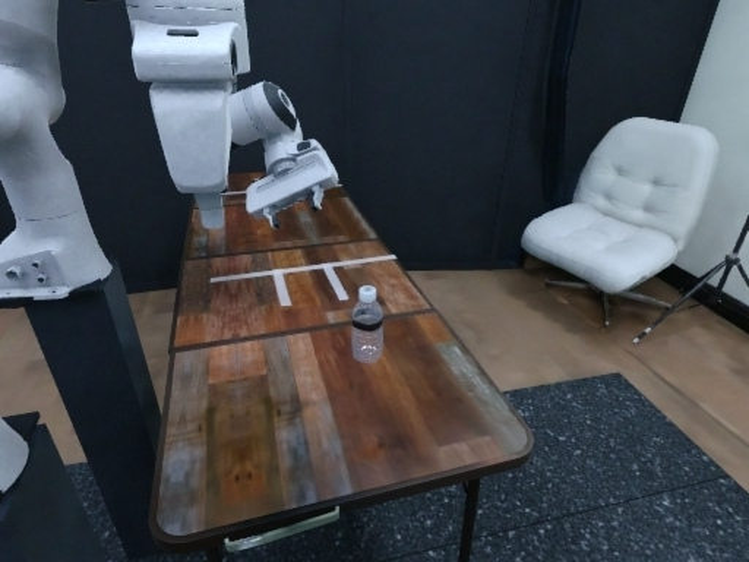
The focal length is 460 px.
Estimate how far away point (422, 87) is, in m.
2.290
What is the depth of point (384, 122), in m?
2.367
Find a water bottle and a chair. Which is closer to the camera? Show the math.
Water bottle: pixel (372, 313), depth ≈ 88.1 cm
Chair: pixel (654, 188), depth ≈ 205.2 cm
Depths: 88.1 < 205.2
Answer: water bottle
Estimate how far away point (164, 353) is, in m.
2.079
